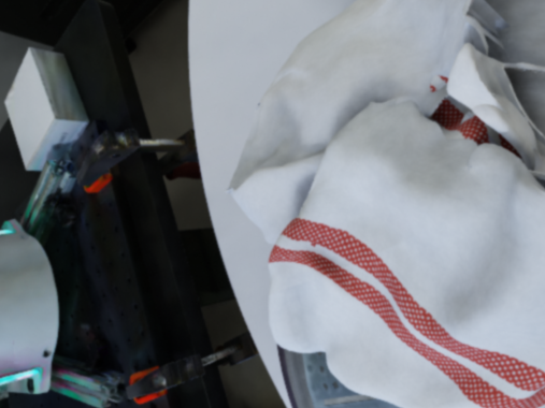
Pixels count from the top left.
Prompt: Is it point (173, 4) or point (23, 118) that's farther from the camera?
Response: point (173, 4)

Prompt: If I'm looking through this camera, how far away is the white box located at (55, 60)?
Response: around 0.546m

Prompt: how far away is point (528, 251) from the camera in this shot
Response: around 0.138m

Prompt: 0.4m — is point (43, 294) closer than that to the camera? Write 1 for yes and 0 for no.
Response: 0

